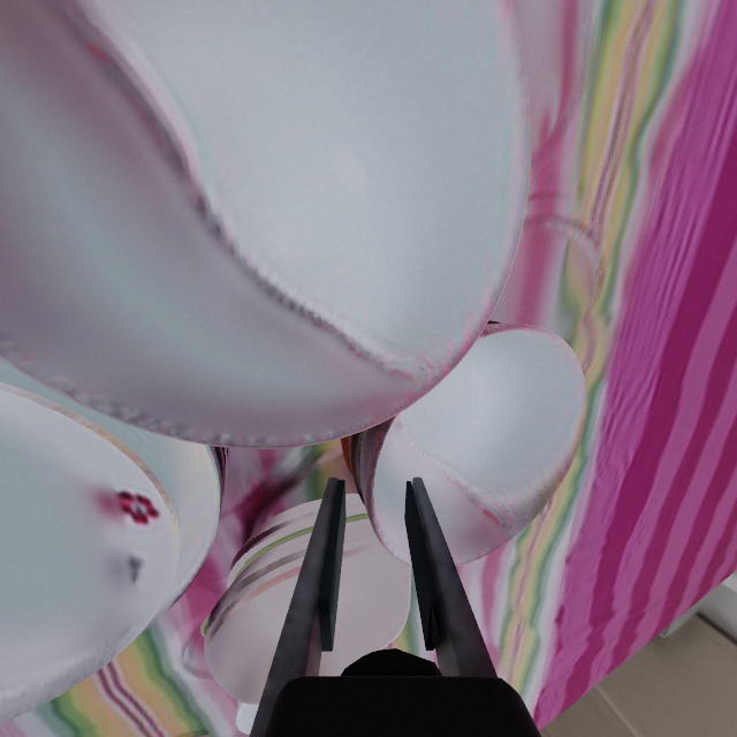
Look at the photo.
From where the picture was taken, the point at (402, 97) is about 78mm away.
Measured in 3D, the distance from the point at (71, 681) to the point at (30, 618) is 32mm.
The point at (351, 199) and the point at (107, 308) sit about 83mm from each other.
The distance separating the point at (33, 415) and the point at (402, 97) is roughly 164mm.
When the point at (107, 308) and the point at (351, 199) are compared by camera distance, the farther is the point at (351, 199).
